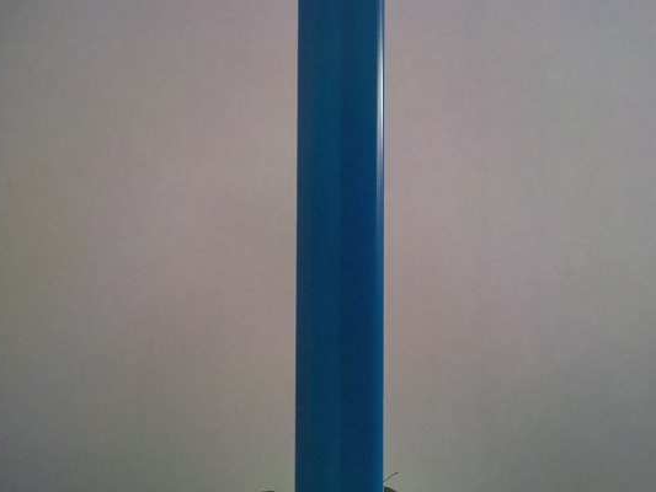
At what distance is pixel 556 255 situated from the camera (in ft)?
1.693

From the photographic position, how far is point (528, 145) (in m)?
0.518

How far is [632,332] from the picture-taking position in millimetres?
516

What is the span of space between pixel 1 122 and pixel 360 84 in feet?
1.626

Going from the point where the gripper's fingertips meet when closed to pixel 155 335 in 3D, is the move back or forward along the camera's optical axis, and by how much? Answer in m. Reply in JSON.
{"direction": "forward", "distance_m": 0.412}

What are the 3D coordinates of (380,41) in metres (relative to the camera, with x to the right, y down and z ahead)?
(0.003, -0.013, 0.056)

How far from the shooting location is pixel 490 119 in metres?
0.518

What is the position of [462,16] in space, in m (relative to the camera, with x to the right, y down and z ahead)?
(0.077, -0.132, 0.520)

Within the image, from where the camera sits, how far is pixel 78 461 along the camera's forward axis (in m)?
0.505

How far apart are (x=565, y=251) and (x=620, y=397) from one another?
8.9 centimetres

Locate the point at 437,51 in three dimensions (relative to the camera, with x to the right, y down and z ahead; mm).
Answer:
(63, -112, 519)

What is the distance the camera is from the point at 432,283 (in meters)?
0.514

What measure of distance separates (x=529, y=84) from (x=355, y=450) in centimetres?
49.0

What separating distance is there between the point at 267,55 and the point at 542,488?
0.954ft

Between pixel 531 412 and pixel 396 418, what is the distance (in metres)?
0.076

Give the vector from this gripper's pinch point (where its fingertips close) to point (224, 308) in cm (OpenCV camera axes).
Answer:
(-5.8, 0.4, 41.4)

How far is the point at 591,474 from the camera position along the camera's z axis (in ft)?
1.680

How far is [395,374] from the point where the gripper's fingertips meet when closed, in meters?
0.419

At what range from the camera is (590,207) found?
0.518 meters

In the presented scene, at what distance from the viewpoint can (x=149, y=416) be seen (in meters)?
0.507

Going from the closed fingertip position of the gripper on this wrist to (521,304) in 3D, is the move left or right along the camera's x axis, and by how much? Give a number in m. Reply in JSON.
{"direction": "right", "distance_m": 0.111}

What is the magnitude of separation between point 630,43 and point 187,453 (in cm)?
34.4
